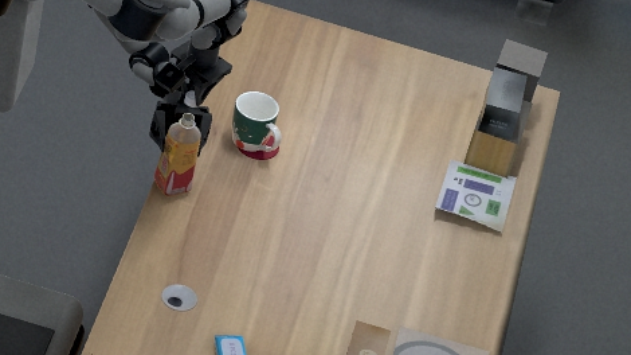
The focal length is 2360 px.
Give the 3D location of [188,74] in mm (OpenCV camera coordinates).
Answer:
(-234, -189, 4351)

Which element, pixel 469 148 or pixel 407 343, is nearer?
pixel 407 343

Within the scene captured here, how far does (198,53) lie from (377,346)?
2.053ft

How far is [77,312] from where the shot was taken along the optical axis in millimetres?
5024

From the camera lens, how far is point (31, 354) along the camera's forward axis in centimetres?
488.3

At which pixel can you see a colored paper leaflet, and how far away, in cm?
[485, 187], 475.9 cm

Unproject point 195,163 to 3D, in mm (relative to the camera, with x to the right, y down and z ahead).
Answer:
(-230, -27, 4525)

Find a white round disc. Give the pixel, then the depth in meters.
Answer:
(169, 296), 4.353 meters

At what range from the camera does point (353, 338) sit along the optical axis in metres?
4.26

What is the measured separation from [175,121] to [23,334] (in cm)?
64.6

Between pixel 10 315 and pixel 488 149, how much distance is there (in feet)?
3.50

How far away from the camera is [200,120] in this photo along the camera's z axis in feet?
14.93

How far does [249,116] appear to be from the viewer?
15.494 ft

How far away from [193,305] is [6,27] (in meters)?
0.61

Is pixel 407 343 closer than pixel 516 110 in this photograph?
Yes

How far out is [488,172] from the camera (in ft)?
15.73

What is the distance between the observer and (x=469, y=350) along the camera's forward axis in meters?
4.40

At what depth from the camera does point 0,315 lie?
194.75 inches

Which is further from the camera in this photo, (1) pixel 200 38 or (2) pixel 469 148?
(2) pixel 469 148
